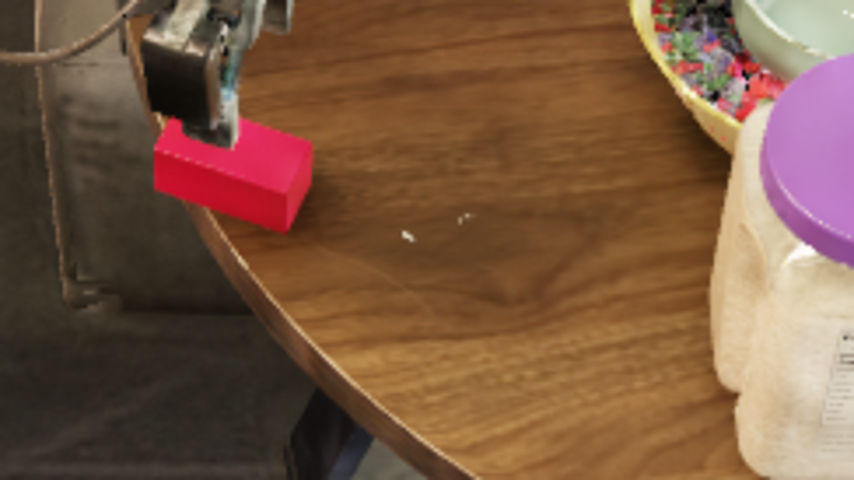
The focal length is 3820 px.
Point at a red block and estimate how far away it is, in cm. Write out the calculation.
Location: (274, 180)
Edges: (158, 140), (307, 190)
Size in pixels = sqrt((307 - 158)^2 + (190 - 140)^2) = 157 px
True size ≈ 6.5 cm
Distance from the camera = focal length * true size / size in pixels = 3820 * 6.5 / 157 = 158.2 cm
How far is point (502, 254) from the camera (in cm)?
157.0
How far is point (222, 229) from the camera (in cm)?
158.1
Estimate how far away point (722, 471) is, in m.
1.502
